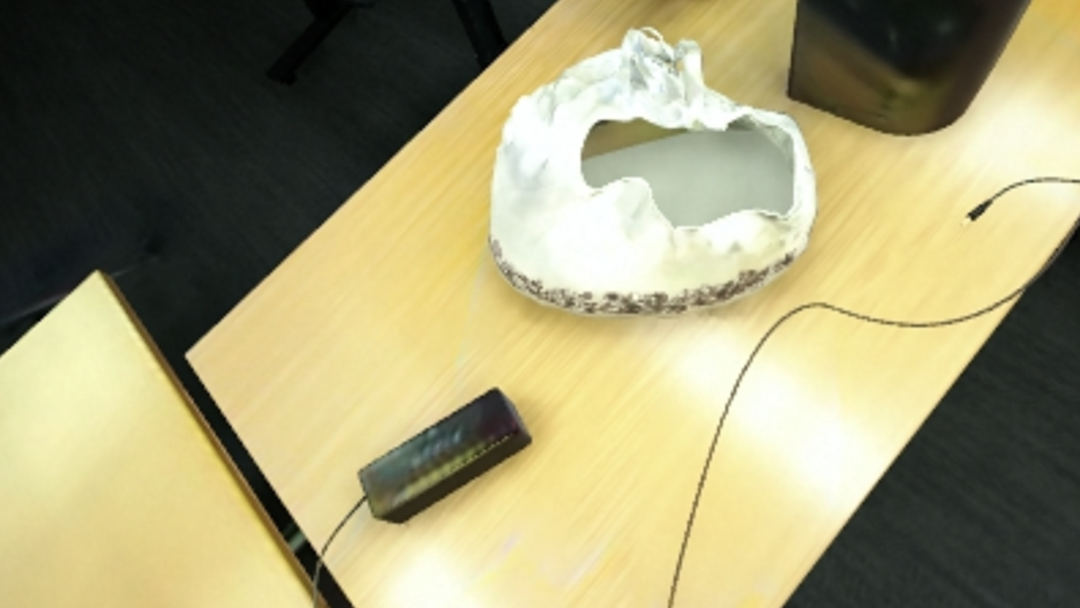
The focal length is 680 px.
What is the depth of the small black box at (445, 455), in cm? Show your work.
Physical size ≈ 19.0 cm
Opposite edges: (368, 504), (517, 412)
Apparent size = √((517 − 368)² + (504 − 412)²) = 175 px
Depth = focal length × physical size ÷ apparent size = 680 × 19.0 ÷ 175 = 73.8 cm
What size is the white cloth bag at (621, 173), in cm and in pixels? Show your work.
Physical size ≈ 36.1 cm
Opposite edges: (493, 173), (814, 173)
Apparent size = 814 − 493 = 321 px
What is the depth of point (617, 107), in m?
0.744
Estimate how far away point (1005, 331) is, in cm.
138.3
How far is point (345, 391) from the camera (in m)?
0.902
